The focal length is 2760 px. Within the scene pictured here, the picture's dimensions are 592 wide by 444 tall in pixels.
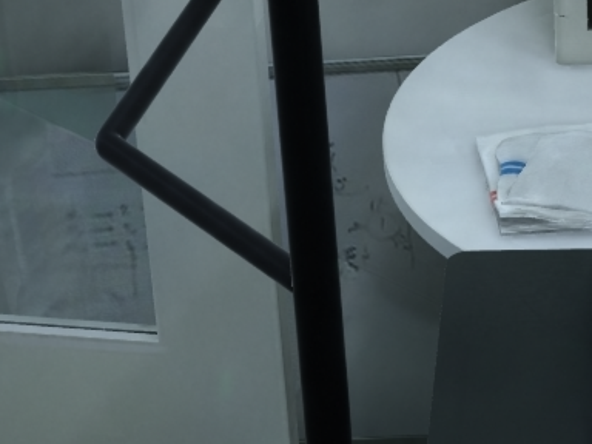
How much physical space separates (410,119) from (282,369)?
1.671ft

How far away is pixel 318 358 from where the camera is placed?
1.89 m

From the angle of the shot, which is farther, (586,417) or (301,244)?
(586,417)

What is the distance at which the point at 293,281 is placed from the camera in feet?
6.15

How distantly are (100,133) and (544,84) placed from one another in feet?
4.08

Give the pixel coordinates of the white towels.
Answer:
[548,219]

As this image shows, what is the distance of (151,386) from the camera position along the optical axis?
364.0cm

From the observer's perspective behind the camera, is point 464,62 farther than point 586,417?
Yes

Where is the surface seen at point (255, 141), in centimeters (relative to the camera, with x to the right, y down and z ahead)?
(-5.1, -10.0, 342.1)

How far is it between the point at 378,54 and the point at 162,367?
50.6cm

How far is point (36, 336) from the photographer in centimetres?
364.7

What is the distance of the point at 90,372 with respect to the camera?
3.65 m

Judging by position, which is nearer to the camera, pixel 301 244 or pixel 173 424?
pixel 301 244

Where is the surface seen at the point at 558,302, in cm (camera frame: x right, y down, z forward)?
(24.4, 7.5, 255.2)

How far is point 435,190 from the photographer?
9.988ft

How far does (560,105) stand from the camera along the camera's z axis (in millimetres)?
3204

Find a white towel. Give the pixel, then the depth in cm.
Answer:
[588, 164], 300.6 cm

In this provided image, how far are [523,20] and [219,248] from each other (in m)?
0.48

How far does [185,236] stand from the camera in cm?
351.4
